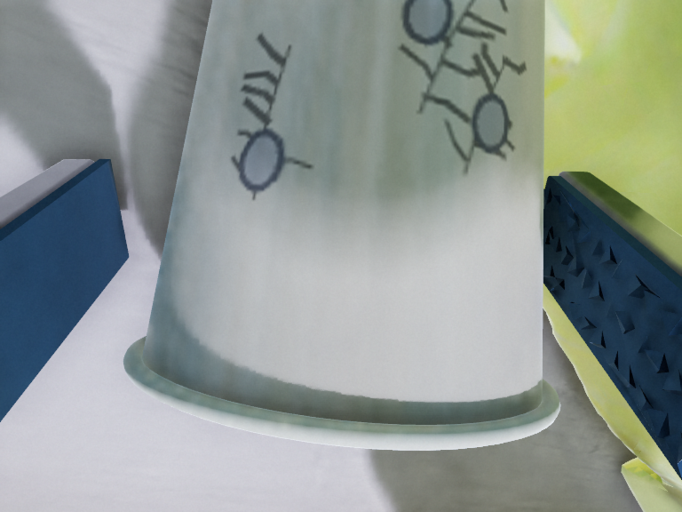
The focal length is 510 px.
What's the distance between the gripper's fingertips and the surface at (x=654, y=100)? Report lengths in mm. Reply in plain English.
From the end effector fingertips to the surface at (x=654, y=100) it is 65 mm.
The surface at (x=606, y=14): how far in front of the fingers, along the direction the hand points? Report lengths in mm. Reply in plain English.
The approach depth from the fingertips to the surface at (x=606, y=14) is about 19 mm.
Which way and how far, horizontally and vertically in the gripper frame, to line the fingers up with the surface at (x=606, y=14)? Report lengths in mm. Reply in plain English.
The alignment correction needed for the surface at (x=606, y=14) in the end effector's frame is 54 mm right and 34 mm up.
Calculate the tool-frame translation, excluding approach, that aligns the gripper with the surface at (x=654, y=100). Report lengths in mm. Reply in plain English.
To line the gripper up with the surface at (x=654, y=100) in its own frame, it should move 61 mm right and 20 mm up.
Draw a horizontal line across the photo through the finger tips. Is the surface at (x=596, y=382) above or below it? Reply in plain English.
In the photo, the surface at (x=596, y=382) is below the finger tips.
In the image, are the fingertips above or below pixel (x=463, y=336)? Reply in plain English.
The fingertips appear above pixel (x=463, y=336) in the image.
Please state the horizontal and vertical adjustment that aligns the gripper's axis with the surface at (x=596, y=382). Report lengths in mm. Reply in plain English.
To center the surface at (x=596, y=382) on the tool axis, the gripper moves 77 mm right and 63 mm down.
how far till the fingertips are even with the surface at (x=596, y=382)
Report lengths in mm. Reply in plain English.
Along the gripper's pointing direction, the surface at (x=596, y=382) lies ahead of the fingertips by 23 mm.
